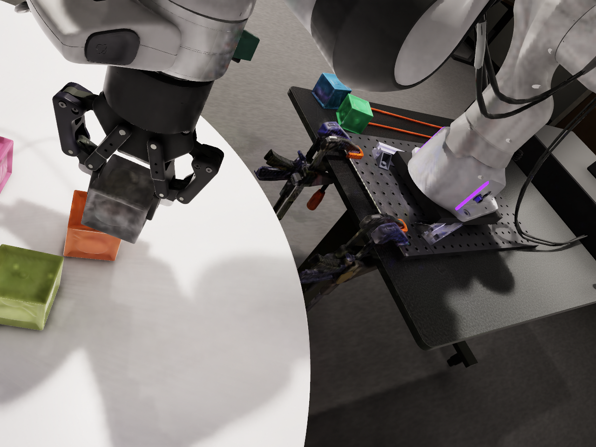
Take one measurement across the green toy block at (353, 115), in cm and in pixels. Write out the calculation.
Real span ~ 7.8 cm
Opposite edges: (344, 129), (364, 99)
Apparent span = sqrt((364 - 344)**2 + (129 - 99)**2) = 36 px
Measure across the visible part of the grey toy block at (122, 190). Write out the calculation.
Real span ~ 7.6 cm
Opposite edges: (106, 233), (134, 162)
Apparent span = sqrt((134 - 106)**2 + (233 - 162)**2) = 76 px
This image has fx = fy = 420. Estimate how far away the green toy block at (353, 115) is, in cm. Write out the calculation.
Depth = focal length * real span / apparent span = 420 * 7.8 / 36 = 91.0 cm
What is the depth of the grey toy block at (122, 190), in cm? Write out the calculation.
Depth = focal length * real span / apparent span = 420 * 7.6 / 76 = 42.0 cm
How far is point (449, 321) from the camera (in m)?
0.674
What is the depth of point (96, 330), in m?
0.434
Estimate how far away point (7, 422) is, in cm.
35.5
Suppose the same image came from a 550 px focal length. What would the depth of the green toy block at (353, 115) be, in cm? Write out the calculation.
Depth = focal length * real span / apparent span = 550 * 7.8 / 36 = 119.2 cm
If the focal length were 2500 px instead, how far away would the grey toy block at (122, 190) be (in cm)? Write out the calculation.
Depth = focal length * real span / apparent span = 2500 * 7.6 / 76 = 250.0 cm
